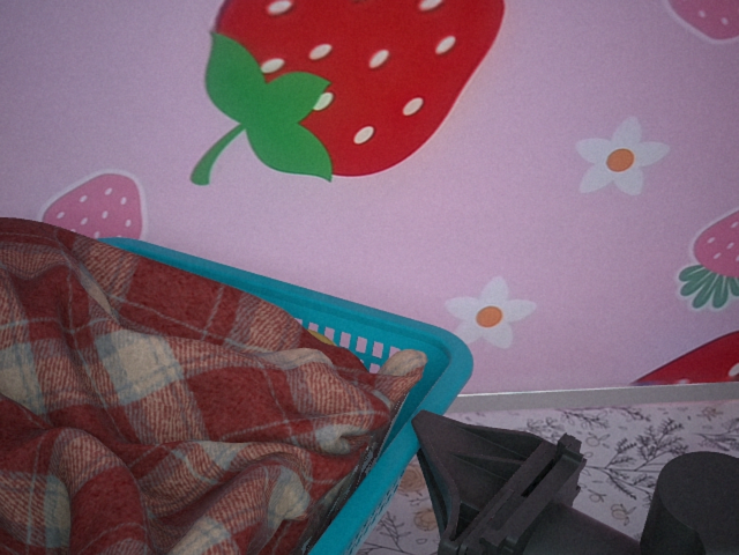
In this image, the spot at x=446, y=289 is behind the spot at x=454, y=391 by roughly 26 cm.
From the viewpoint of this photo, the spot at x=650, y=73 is 128 cm away.
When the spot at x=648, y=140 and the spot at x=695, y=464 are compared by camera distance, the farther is the spot at x=648, y=140.
